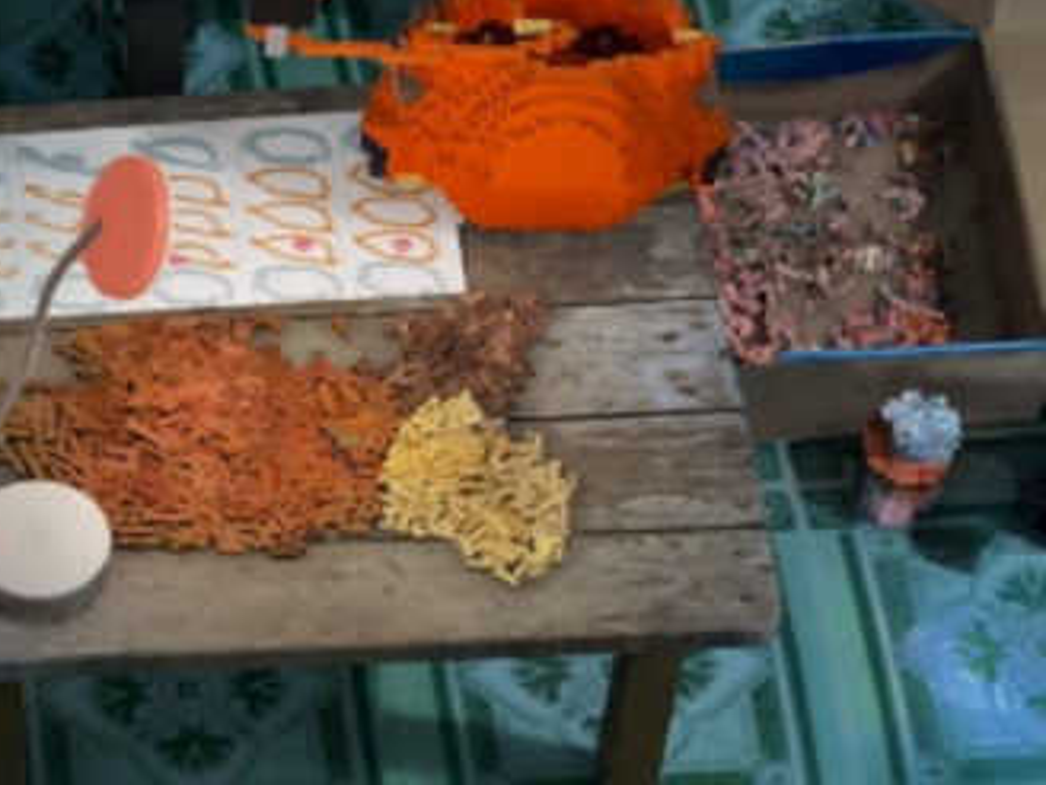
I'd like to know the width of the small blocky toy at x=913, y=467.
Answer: Around 0.07 metres.
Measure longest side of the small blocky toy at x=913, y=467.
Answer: Around 0.11 metres.
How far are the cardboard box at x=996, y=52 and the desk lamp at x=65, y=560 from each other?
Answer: Around 1.03 metres.
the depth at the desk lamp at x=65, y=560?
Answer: Around 2.96 metres.
